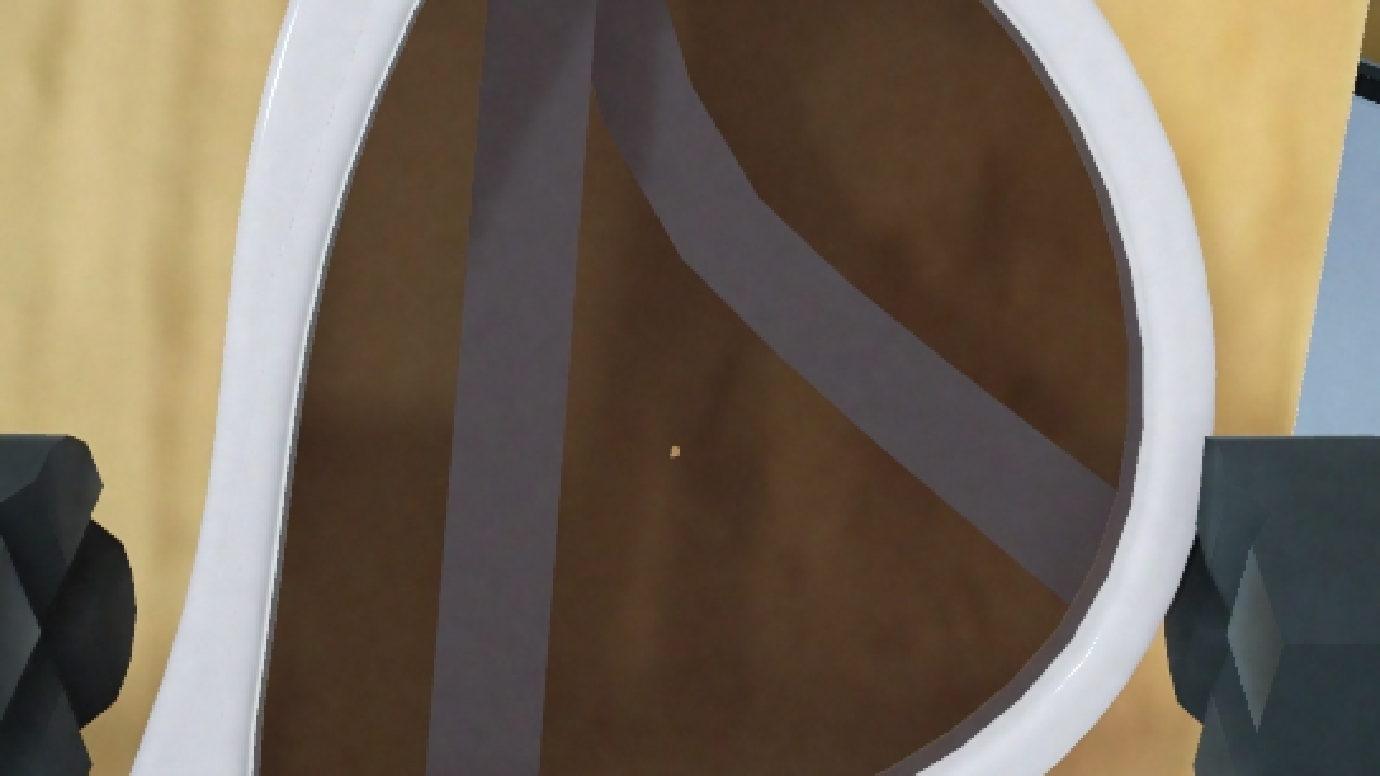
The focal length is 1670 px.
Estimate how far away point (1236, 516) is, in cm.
8.7
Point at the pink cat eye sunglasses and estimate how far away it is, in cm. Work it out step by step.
Position in the image: (884, 483)
Opposite edges: (228, 319), (1196, 518)
Size in the image = √((1196 - 228)² + (518 - 319)²) = 988 px
Actual size ≈ 5.3 cm
Depth = focal length × actual size / size in the image = 1670 × 5.3 / 988 = 9.0 cm
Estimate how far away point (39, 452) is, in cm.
8.8
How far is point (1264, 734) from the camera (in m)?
0.082
